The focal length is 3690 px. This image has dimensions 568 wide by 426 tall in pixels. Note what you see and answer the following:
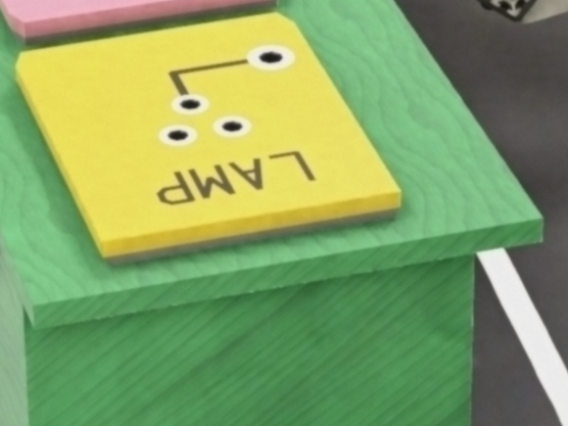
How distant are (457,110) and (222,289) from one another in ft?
0.33

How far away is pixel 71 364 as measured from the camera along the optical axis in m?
0.95

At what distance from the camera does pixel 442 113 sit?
1.00m

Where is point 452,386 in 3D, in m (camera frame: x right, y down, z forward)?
(0.045, 0.047, 0.994)

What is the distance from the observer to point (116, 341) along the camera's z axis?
95.3 cm

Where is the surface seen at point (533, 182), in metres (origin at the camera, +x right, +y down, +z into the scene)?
(0.081, -0.010, 1.204)

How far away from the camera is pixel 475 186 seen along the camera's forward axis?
38.20 inches

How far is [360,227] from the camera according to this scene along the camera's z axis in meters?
0.95

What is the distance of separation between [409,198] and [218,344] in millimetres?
63

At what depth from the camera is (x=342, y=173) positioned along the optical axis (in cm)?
96.1

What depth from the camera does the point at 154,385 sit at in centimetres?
96.4

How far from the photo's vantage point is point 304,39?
1.04 m
